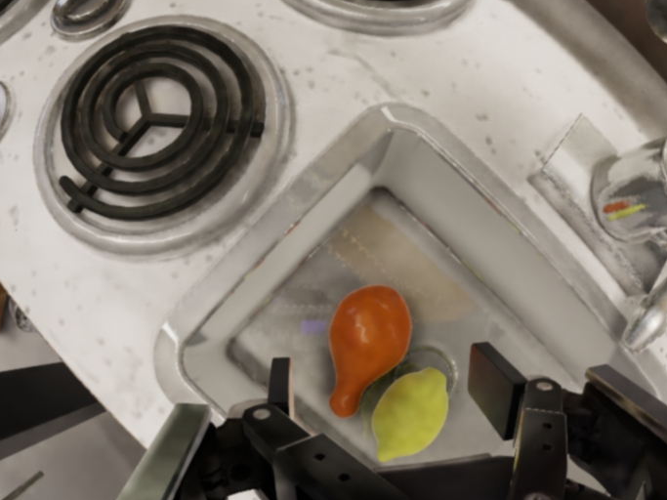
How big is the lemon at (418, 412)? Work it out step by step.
Physical span: about 4.3 cm
Edge pixels: (372, 420), (448, 407)
Apparent span = sqrt((448 - 372)^2 + (420 - 407)^2) = 77 px
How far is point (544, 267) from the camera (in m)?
0.204
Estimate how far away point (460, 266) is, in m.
0.268
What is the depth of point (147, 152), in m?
0.191
